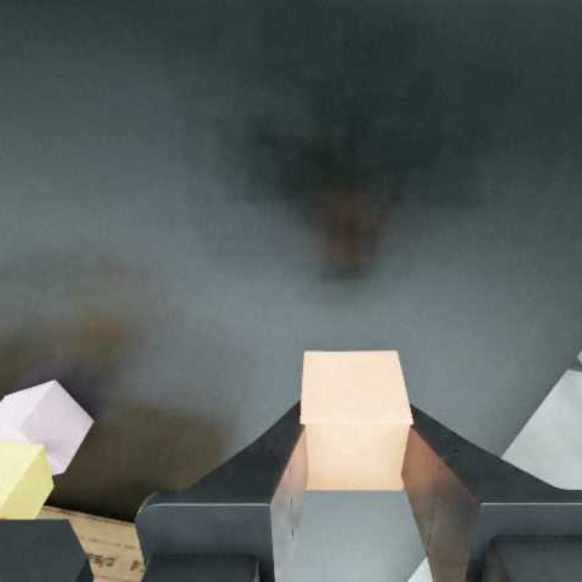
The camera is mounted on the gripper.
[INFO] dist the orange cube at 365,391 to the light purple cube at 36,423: 0.177m.
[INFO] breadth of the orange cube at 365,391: 0.034m.
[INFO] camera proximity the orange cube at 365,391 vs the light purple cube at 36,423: The orange cube.
